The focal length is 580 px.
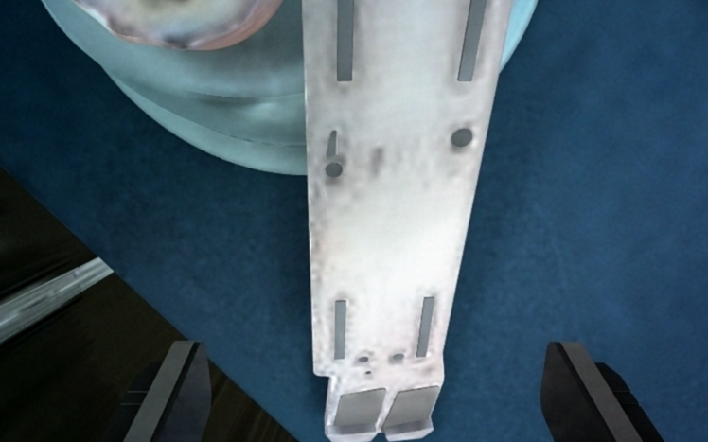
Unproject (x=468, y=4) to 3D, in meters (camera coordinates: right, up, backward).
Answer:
(0.034, 0.064, -0.171)

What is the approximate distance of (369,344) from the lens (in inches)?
10.41

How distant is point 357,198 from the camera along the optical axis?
212 mm

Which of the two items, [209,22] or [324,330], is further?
[324,330]

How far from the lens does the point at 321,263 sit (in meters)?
0.231

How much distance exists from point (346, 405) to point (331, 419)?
0.051 feet

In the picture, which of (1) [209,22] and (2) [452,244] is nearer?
(1) [209,22]

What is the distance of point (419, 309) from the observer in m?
0.253

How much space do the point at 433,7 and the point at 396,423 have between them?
218 mm

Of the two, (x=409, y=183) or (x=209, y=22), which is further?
(x=409, y=183)

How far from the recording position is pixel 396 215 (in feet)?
0.717

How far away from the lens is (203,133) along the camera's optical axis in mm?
302

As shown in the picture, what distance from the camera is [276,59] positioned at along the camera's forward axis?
0.652 feet

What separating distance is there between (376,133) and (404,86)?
1.9cm

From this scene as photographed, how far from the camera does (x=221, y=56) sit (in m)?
0.200

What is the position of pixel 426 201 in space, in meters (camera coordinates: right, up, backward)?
(0.027, 0.007, -0.216)

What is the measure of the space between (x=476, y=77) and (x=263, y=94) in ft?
0.241
